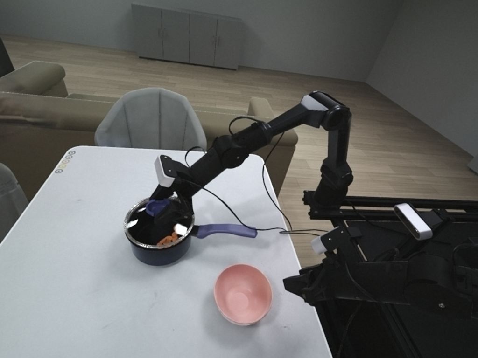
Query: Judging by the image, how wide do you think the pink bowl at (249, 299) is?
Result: approx. 12.8 centimeters
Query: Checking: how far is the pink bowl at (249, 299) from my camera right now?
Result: approx. 56.4 centimeters
